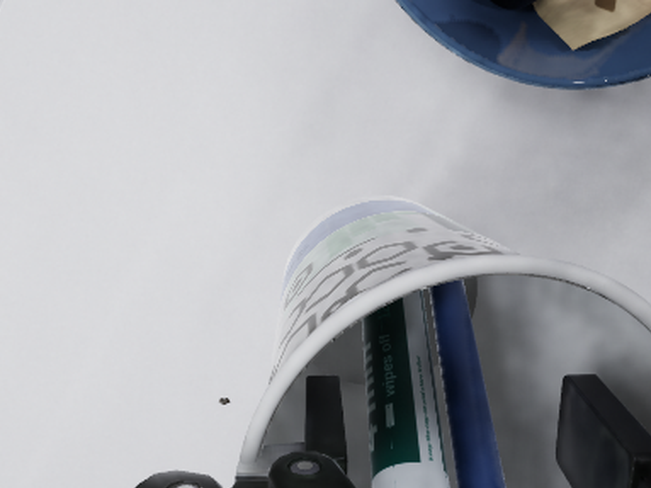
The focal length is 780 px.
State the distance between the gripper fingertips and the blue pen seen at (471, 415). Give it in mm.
13 millimeters
